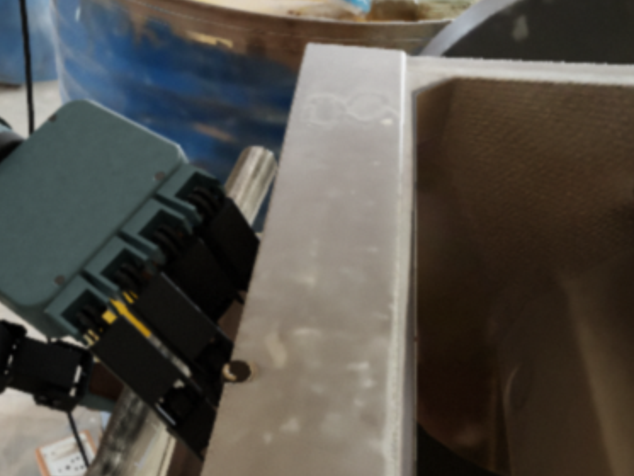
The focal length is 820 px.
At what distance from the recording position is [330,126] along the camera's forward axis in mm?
462

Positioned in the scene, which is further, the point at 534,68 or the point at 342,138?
the point at 534,68

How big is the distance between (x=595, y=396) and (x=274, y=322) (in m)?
0.281

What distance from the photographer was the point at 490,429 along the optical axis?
718 millimetres

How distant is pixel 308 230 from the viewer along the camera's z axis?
38.4cm

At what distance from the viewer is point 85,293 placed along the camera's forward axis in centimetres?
36.1

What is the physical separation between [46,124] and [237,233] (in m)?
0.119

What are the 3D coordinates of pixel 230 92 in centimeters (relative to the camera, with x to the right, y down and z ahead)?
(-8.4, -14.1, 80.4)

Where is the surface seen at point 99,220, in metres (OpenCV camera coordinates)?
(-0.101, -0.008, 0.380)

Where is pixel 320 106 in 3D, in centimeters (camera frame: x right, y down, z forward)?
(0.2, -7.6, 48.0)

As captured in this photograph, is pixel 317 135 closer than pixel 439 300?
Yes

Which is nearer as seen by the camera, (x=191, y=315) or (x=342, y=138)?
(x=191, y=315)

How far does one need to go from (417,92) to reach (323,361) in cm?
23.6

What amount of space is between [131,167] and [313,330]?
13.1 cm

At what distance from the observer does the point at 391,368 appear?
313mm

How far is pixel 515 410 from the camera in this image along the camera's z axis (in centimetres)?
59.1

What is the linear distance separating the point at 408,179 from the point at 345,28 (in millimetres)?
367

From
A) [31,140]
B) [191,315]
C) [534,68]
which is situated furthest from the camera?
[534,68]

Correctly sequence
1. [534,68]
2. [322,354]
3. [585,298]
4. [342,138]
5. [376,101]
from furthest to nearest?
[585,298] > [534,68] > [376,101] > [342,138] > [322,354]

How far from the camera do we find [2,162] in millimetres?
417

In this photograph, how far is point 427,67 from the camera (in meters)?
0.529

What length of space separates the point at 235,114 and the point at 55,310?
48.6cm

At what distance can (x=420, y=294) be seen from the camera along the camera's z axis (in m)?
0.632
